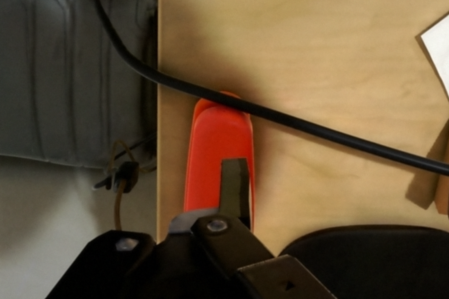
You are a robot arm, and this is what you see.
[request] left or right of the jaws: the brown cord at pixel (121, 184)
[reply] left
[request] How far is the surface at (358, 216) from the fingertips, broken down into sideways, up-down and forward-back (centimeters)? No need to be exact.
[reply] right: 5 centimetres, down: 11 centimetres, forward: 18 centimetres
[request] Hey, is the surface at (427, 106) within 10 centimetres of your fingertips right now?
[reply] no
[request] How far above or below the gripper's pointing line is the brown cord at pixel (121, 184) in the wrist camera image (centimeters)? No need to be exact.
[reply] down: 17 centimetres
[request] fingertips to the brown cord at pixel (121, 184), forward component along the gripper's pointing direction only (centimeters)? No need to be exact.
[reply] roughly 35 centimetres
